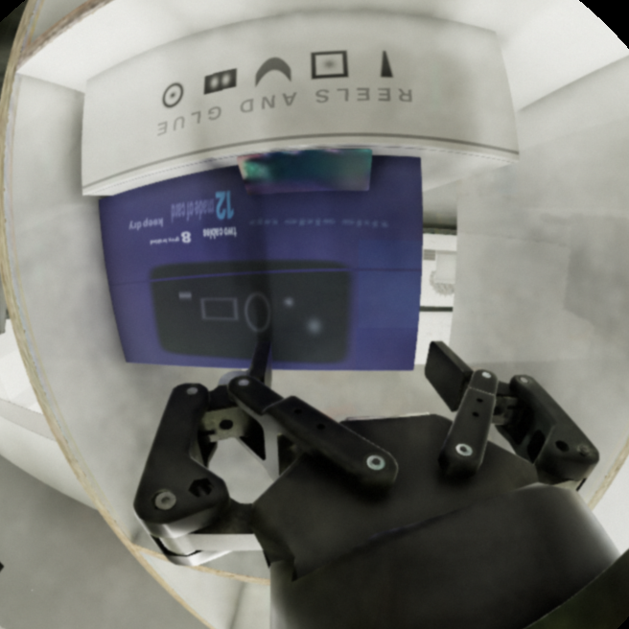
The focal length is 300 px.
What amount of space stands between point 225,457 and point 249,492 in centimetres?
4.8

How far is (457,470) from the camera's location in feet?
0.205

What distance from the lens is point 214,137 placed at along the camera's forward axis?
0.104m

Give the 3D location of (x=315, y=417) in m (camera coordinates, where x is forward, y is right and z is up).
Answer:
(0.080, 0.001, -0.029)

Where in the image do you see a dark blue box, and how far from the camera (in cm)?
[265, 236], 13.5 cm

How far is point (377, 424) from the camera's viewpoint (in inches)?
3.44

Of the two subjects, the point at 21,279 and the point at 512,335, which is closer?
the point at 21,279

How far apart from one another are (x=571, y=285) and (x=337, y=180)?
156mm

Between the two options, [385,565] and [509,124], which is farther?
[509,124]

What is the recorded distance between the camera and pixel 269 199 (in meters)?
0.130

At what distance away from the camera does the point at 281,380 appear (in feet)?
1.200

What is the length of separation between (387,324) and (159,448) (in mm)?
112

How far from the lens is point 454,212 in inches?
41.58

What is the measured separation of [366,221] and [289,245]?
0.122 feet

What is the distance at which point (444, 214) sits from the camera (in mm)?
1064

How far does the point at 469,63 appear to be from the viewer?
85mm

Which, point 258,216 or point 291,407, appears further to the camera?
point 258,216

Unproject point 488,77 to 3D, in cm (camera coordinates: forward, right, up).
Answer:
(8.6, 7.7, 10.5)

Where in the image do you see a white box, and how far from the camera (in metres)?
(445,117), 0.095 metres
